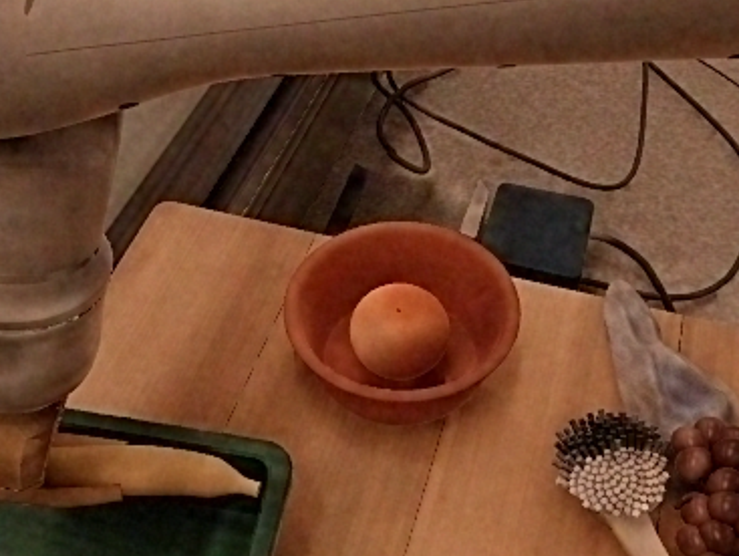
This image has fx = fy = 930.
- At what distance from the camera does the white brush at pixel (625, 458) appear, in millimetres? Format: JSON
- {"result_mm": 602}
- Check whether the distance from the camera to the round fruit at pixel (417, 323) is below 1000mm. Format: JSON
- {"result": true}
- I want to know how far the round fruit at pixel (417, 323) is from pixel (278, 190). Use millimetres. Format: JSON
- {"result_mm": 883}
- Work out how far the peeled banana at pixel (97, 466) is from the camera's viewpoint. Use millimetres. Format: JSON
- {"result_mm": 504}
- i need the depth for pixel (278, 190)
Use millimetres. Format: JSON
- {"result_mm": 1498}
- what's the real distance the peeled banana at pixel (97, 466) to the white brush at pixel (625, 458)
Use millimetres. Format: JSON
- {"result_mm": 327}
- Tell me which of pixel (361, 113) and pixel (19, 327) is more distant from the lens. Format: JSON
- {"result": "pixel (361, 113)"}
